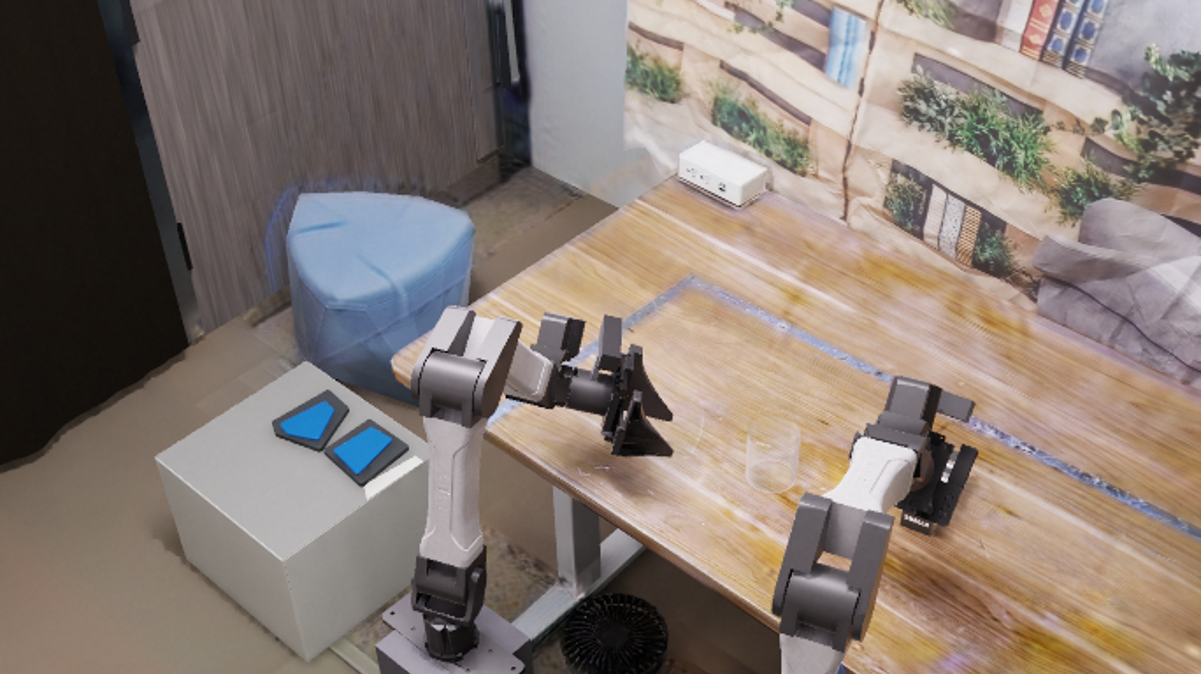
The image puts the black slatted disc at x=604, y=664 at a depth of two hundred eighty-nine centimetres.
The width across the clear beaker at x=771, y=439 works out to seven centimetres.
The maximum extent of the clear beaker at x=771, y=439 is roughly eleven centimetres.
Between the clear beaker at x=771, y=439 and the white box at x=720, y=164, the nearer to the camera turns out to be the clear beaker.
Going straight from the clear beaker at x=771, y=439 to the black slatted disc at x=604, y=664 covers ninety-three centimetres.
